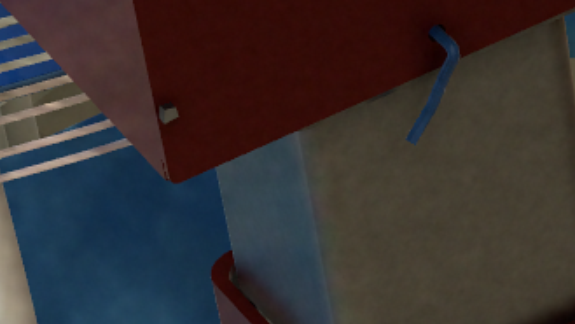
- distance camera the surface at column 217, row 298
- roughly 2.01m
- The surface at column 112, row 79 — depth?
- roughly 1.79m
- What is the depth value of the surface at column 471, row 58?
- roughly 1.86m
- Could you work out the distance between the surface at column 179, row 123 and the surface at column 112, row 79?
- roughly 0.04m
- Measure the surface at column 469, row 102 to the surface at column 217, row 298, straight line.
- roughly 0.19m
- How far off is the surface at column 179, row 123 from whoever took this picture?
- roughly 1.77m
